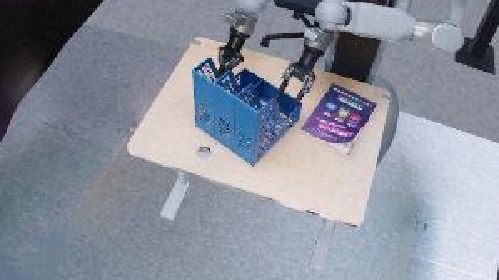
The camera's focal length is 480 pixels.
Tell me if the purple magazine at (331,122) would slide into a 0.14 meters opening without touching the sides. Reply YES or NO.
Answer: NO
